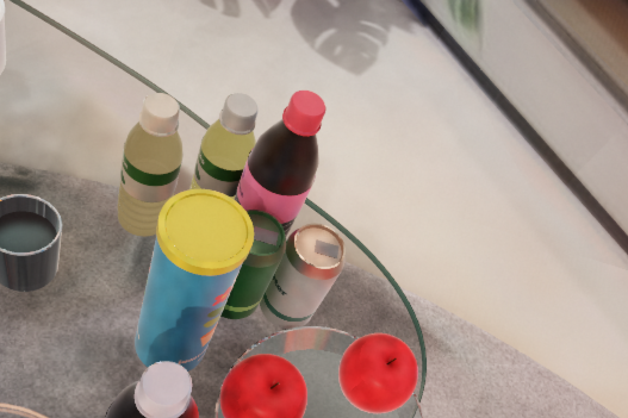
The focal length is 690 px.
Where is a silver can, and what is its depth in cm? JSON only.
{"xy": [296, 278], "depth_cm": 62.2}
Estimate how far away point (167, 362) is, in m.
0.412
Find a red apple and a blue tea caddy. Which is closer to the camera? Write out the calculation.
Red apple: pixel (275, 393), depth ≈ 58.7 cm
Blue tea caddy: pixel (207, 263), depth ≈ 47.8 cm
Compare the depths: 47.8 < 58.7
Answer: blue tea caddy
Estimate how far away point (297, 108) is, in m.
0.545
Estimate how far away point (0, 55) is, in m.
0.704
